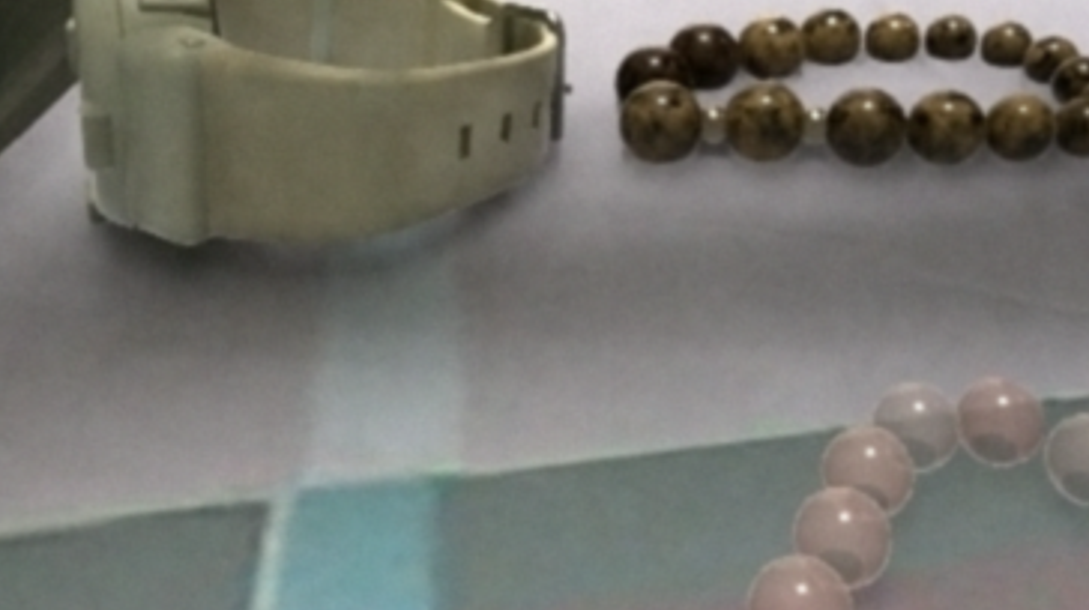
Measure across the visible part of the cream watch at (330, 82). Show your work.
Real size ≈ 5.9 cm
Edges: (81, 82), (565, 82)
Apparent size = 565 − 81 = 484 px
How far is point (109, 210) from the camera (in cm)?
13.0
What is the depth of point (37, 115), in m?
1.144
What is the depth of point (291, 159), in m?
0.120
